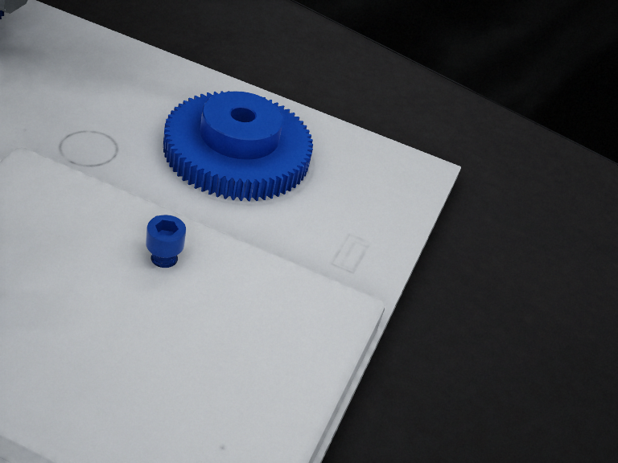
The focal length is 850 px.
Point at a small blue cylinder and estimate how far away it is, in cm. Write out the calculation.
Position in the image: (162, 234)
Edges: (165, 214), (165, 267)
Apparent size = 267 - 214 = 53 px
Real size ≈ 1.8 cm
Distance = focal length · real size / apparent size = 850 · 1.8 / 53 = 28.9 cm
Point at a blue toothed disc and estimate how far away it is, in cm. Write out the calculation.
Position in the image: (260, 162)
Edges: (163, 138), (312, 153)
Apparent size = √((312 - 163)² + (153 - 138)²) = 150 px
Real size ≈ 6.2 cm
Distance = focal length · real size / apparent size = 850 · 6.2 / 150 = 35.1 cm
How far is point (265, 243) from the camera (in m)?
0.325
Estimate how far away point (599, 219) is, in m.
0.388
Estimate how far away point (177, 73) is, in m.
0.398
